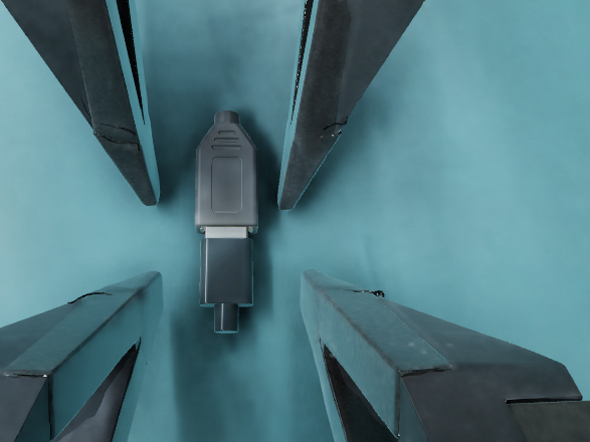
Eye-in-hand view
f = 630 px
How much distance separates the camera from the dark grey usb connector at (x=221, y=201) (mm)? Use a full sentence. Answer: From where the picture was taken, the dark grey usb connector at (x=221, y=201) is about 173 mm away.
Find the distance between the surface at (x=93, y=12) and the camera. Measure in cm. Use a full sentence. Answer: The range from the camera to the surface at (x=93, y=12) is 13.1 cm.
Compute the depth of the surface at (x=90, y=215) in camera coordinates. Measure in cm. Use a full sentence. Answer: The distance between the lens and the surface at (x=90, y=215) is 17.9 cm.
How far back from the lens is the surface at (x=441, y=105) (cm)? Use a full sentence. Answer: Relative to the camera, the surface at (x=441, y=105) sits at a depth of 19.8 cm.
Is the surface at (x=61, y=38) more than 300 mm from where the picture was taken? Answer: no
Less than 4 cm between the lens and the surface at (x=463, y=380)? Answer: no
